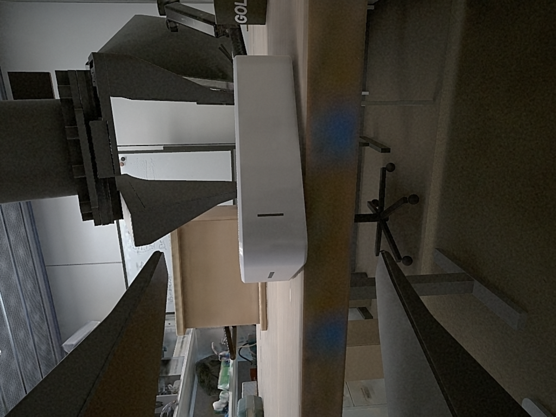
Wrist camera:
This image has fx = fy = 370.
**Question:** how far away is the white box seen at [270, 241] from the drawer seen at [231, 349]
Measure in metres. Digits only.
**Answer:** 0.38

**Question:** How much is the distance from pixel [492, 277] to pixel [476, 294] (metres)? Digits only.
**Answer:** 0.09

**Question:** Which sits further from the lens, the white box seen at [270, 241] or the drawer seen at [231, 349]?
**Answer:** drawer

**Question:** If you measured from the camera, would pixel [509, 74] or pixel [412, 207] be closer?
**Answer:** pixel [509, 74]

